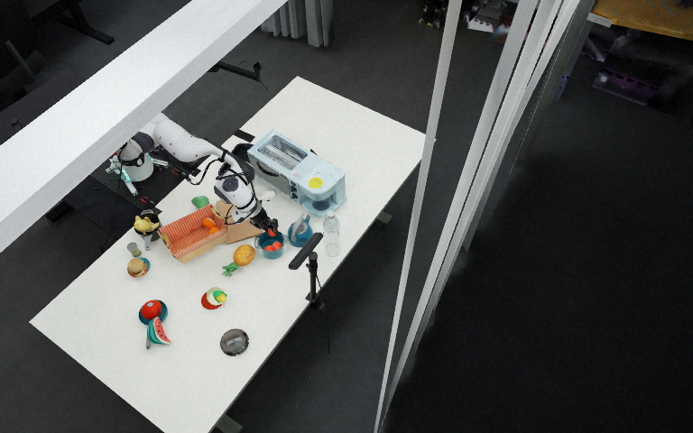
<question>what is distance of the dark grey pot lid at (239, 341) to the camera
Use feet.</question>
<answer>6.7</answer>
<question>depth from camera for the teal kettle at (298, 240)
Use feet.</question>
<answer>7.5</answer>
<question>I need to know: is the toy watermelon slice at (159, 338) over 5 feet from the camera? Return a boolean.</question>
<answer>true</answer>
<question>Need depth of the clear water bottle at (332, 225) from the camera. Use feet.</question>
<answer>6.8</answer>
